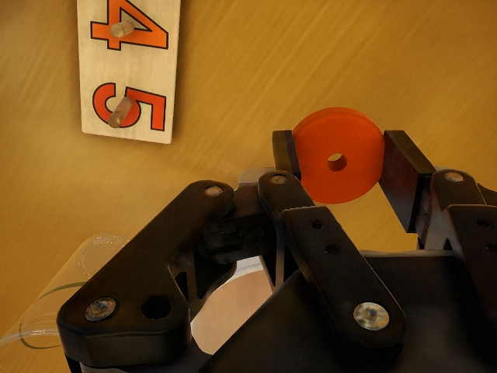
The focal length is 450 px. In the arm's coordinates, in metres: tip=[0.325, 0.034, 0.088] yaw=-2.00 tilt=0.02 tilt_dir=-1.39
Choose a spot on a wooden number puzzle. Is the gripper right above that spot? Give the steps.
Wooden number puzzle: at (109, 67)
Where the gripper would land: (301, 77)
Offset right in the picture ≈ -0.108 m
Offset up in the picture ≈ 0.011 m
Picture right, in the arm's axes = (cos(yaw), sin(yaw)) = (cos(-2.00), sin(-2.00)) = (-0.416, -0.909)
Picture up, in the arm's axes = (-sin(yaw), cos(yaw)) = (0.909, -0.416)
Move = offset right × picture right + offset up × picture up = -0.108 × (-0.416, -0.909) + 0.011 × (0.909, -0.416) = (0.055, 0.094) m
Target = tip + move = (0.325, 0.034) + (0.055, 0.094) = (0.380, 0.128) m
Length of the move = √(0.055² + 0.094²) = 0.109 m
Lined up (within 0.02 m)? 0.109 ≥ 0.02, so no
